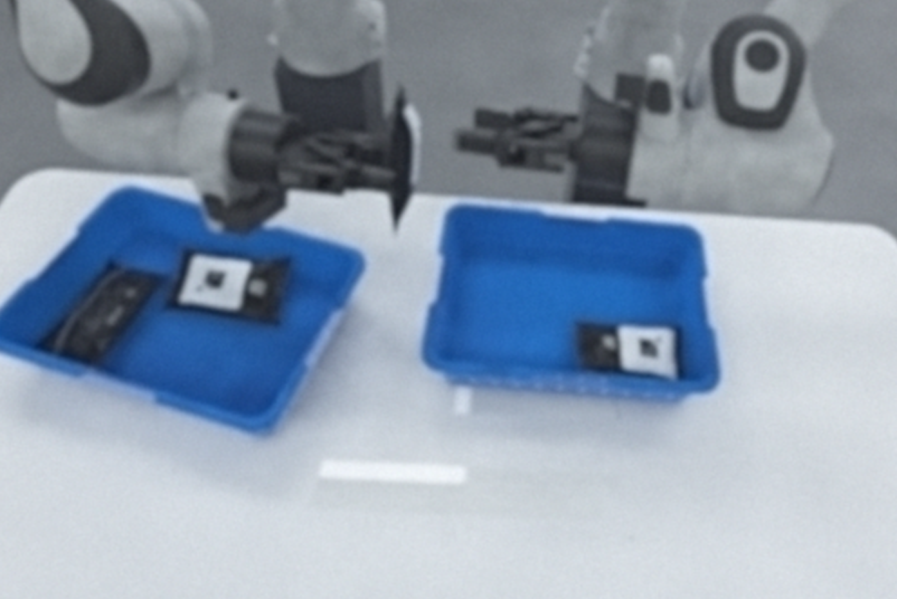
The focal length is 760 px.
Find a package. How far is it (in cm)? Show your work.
Position in the image: (402, 165)
Edges: (402, 88), (402, 217)
Size in the image = 217 - 88 = 129 px
Physical size ≈ 12.1 cm
Depth = focal length * physical size / size in the image = 760 * 12.1 / 129 = 71.3 cm
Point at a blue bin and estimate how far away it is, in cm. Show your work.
Position in the image: (489, 290)
Edges: (436, 292), (708, 314)
Size in the image = sqrt((708 - 436)^2 + (314 - 292)^2) = 273 px
Physical size ≈ 31.8 cm
Depth = focal length * physical size / size in the image = 760 * 31.8 / 273 = 88.5 cm
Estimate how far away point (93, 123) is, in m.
0.724
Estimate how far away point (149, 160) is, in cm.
73.7
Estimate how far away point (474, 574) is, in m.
0.731
